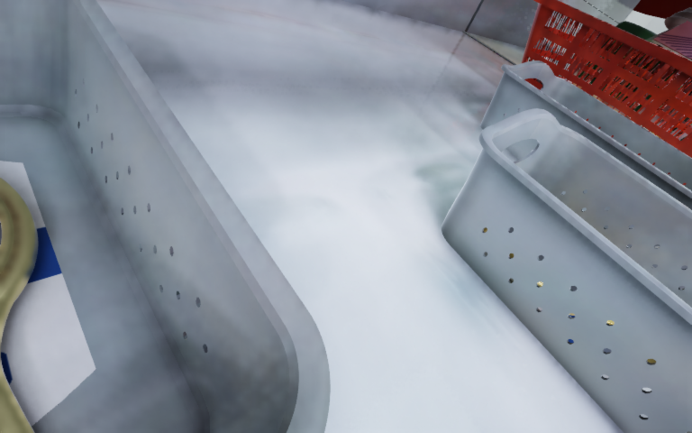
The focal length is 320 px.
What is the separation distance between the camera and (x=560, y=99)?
0.415 metres

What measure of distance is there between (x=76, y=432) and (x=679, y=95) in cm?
81.3

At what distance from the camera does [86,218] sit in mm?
117

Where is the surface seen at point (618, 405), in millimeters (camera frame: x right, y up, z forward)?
(114, -79, 135)

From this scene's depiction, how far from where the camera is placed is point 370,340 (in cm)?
12.6

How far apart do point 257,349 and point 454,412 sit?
0.299ft

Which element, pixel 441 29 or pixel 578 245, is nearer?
pixel 578 245

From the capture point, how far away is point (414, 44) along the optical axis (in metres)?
0.496

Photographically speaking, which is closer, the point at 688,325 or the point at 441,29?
the point at 688,325

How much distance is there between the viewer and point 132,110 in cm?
8.9

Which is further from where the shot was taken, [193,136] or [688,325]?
[193,136]

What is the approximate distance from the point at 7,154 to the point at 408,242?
0.574ft

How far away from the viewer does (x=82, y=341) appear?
3.60 inches

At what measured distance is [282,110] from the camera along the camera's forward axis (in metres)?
0.223

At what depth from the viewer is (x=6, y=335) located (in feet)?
0.284

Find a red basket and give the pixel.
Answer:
[580,44]

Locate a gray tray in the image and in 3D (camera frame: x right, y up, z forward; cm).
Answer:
[613,353], at (10.8, -5.5, 13.0)

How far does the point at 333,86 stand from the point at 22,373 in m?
0.262

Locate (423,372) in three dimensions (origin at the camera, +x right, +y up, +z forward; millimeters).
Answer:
(30, -60, 125)
